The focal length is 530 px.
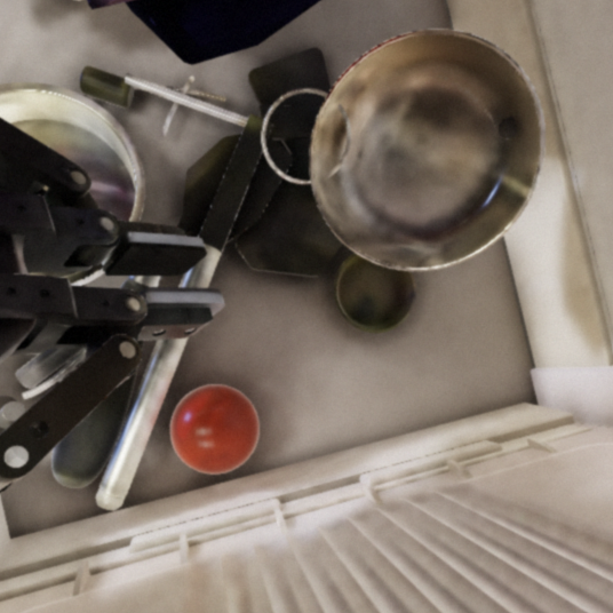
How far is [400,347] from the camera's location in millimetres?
277

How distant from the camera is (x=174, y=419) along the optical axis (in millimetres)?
225

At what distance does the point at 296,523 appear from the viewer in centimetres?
19.5

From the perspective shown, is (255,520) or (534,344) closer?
(255,520)

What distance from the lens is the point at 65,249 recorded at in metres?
0.177

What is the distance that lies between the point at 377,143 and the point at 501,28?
3.79 inches

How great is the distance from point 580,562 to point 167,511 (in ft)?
0.536

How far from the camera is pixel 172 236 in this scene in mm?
206

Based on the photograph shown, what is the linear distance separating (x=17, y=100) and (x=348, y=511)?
0.225 m

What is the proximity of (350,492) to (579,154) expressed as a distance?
172 mm

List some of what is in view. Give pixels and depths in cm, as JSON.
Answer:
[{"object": "utensil", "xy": [117, 87], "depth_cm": 25.1}, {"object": "round metal container", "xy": [446, 190], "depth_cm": 22.9}, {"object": "red ball", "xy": [220, 436], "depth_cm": 21.6}]

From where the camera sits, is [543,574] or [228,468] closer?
[543,574]

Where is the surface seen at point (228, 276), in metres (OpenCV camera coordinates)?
(-0.039, -0.014, 0.265)

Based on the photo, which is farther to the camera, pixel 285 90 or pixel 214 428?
pixel 285 90

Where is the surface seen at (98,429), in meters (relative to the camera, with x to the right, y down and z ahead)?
(-0.087, 0.051, 0.215)

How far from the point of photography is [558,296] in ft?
0.860

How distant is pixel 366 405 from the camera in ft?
0.887

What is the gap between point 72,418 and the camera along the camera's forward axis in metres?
0.144
